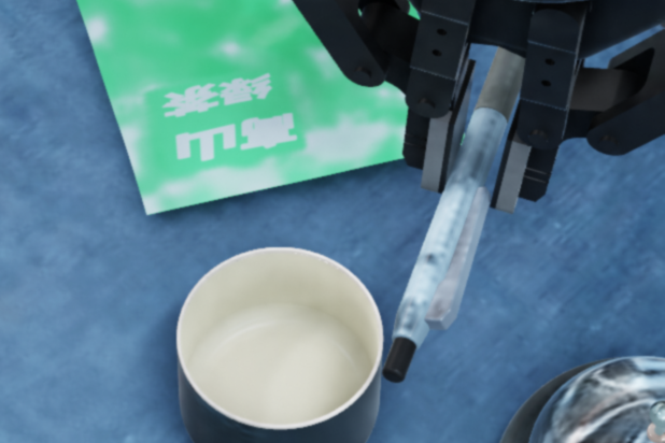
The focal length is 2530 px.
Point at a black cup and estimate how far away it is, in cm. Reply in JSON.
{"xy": [285, 314], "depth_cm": 73.7}
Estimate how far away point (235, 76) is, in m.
0.781
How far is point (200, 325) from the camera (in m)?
0.722
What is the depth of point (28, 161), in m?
0.774
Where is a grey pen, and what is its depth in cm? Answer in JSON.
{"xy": [455, 244], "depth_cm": 68.5}
